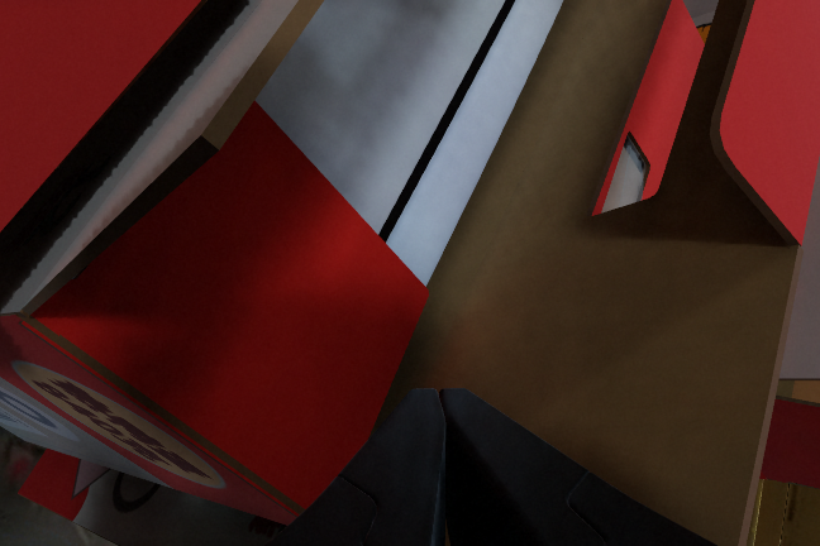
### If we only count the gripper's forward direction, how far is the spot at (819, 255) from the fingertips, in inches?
Approximately 7.3 inches.

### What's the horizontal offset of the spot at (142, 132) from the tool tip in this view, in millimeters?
57 millimeters to the left.

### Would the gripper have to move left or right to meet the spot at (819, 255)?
For the spot at (819, 255), it's right.

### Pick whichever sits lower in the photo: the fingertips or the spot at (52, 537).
The spot at (52, 537) is lower in the photo.

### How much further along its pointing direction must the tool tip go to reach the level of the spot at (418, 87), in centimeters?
11.0 centimeters or so.

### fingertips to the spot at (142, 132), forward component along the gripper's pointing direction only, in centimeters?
About 4.7 centimeters.

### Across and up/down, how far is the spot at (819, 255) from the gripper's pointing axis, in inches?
The gripper should go 6.8 inches to the right and 1.0 inches down.

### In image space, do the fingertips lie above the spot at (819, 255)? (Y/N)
N.

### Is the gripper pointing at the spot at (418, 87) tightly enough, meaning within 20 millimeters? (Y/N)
N

